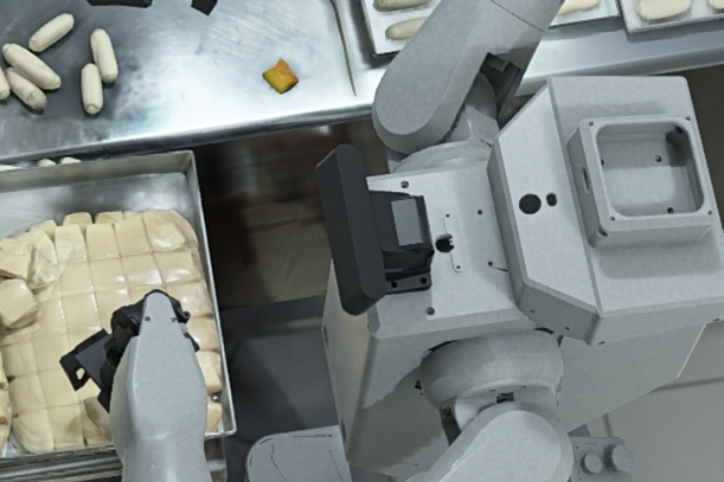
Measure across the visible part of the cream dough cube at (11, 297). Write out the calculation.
True span: about 5.2 cm
Edge pixels: (3, 283), (24, 319)
Span in pixels = sqrt((24 - 3)^2 + (319 - 283)^2) = 42 px
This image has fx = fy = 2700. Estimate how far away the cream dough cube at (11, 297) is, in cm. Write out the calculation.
Depth = focal length * true span / span in pixels = 2700 * 5.2 / 42 = 334.3 cm
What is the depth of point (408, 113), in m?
2.990
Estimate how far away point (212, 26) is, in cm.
379.1
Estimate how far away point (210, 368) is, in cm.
325.3
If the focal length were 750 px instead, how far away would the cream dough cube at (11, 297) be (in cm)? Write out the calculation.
Depth = focal length * true span / span in pixels = 750 * 5.2 / 42 = 92.9 cm
